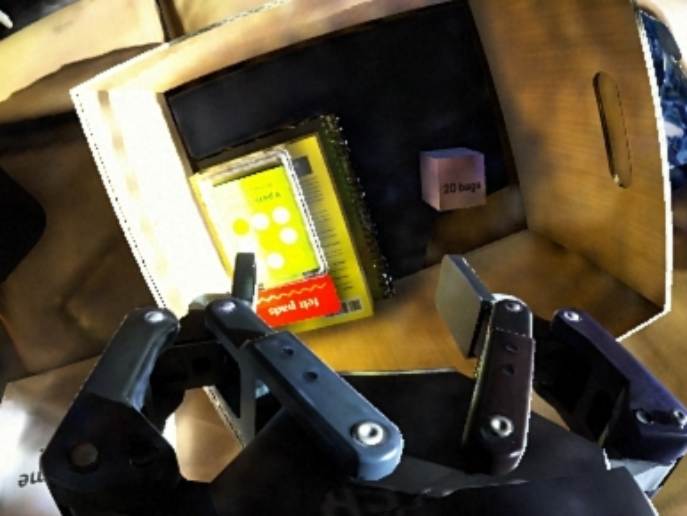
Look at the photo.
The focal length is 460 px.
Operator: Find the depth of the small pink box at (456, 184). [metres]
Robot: 0.463 metres
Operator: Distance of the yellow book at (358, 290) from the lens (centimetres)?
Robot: 49.1 centimetres
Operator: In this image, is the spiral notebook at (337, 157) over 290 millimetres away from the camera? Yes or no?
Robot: yes
